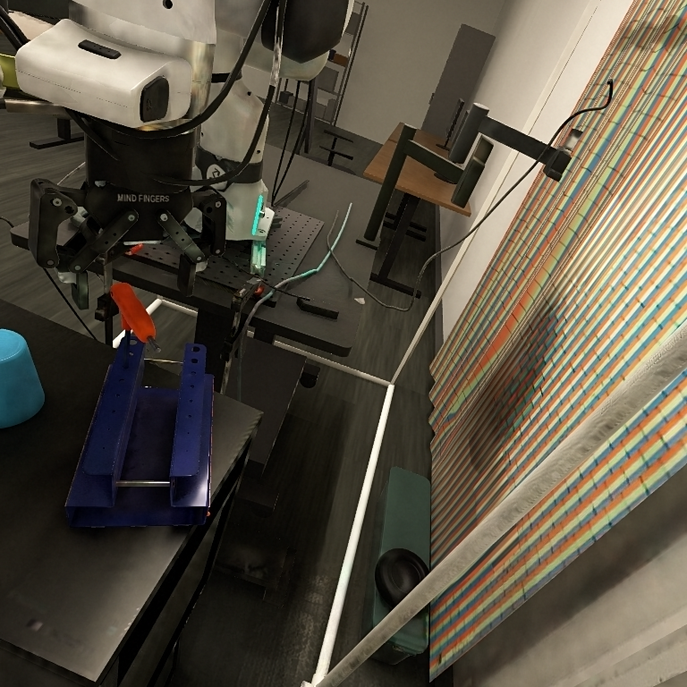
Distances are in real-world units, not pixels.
<question>What's the as-the-crow-flies distance from point x=295, y=369 to point x=573, y=637?</question>
<answer>46.9 inches</answer>
<question>Point x=573, y=637 — depth?</question>
<answer>33.2 inches</answer>
<question>Looking at this photo, what's the depth of point x=278, y=599?</question>
<answer>51.2 inches</answer>
<question>I want to know how far point x=295, y=369 is from the camera.</question>
<answer>68.4 inches</answer>
<question>Tell me the distance from the viewpoint to point x=168, y=663.</question>
<answer>39.9 inches</answer>
<question>In terms of depth, which comes first from the camera: point x=495, y=580 or point x=608, y=161?</question>
<answer>Point x=495, y=580</answer>
<question>I need to know: is point x=478, y=569 over 22 inches from the camera?</question>
<answer>Yes</answer>
<question>What's the distance between point x=168, y=663 and point x=478, y=569?</question>
<answer>30.3 inches</answer>
